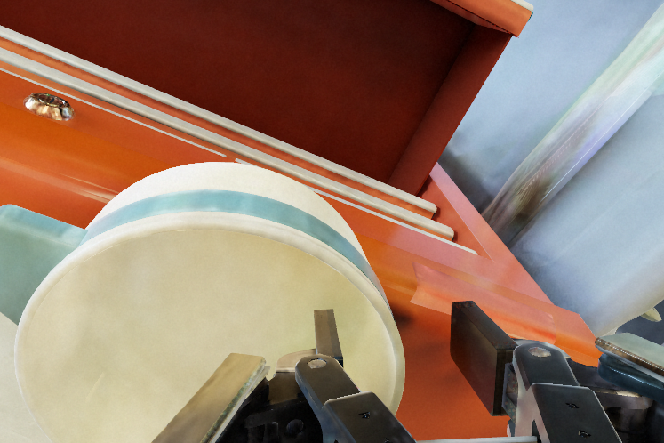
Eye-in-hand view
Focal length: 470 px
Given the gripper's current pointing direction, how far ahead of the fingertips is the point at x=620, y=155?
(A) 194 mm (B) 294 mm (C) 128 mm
B
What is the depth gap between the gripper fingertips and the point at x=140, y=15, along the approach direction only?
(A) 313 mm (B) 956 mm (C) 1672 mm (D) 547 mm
A
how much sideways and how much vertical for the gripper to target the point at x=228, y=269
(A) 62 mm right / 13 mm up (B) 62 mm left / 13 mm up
B
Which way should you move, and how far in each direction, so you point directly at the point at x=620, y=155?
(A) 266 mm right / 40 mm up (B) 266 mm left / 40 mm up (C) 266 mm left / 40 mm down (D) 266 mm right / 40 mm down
A
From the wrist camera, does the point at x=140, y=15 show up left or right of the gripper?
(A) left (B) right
A
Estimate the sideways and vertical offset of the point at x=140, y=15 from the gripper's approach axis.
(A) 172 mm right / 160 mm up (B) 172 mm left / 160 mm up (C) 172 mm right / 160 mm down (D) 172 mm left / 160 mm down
B
